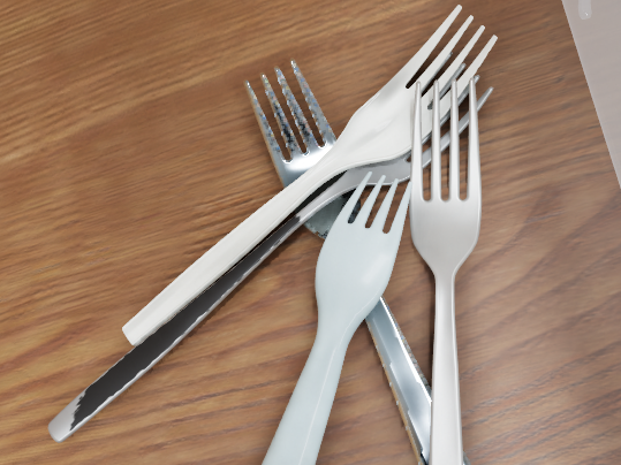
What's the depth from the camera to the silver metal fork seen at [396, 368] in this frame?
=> Seen from the camera, the silver metal fork seen at [396, 368] lies at a depth of 9 inches.
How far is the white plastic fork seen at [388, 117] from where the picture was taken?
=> The distance from the camera to the white plastic fork seen at [388, 117] is 10 inches.
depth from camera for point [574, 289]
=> Point [574, 289] has a depth from the camera of 9 inches.
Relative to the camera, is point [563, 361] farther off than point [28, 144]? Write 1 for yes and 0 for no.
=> 0
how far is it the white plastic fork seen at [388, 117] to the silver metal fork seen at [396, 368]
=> Measured in 3D, the distance from the white plastic fork seen at [388, 117] to the silver metal fork seen at [396, 368] is 4 inches.
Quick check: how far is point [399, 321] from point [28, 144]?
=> The 3D distance between point [399, 321] and point [28, 144] comes to 7 inches.
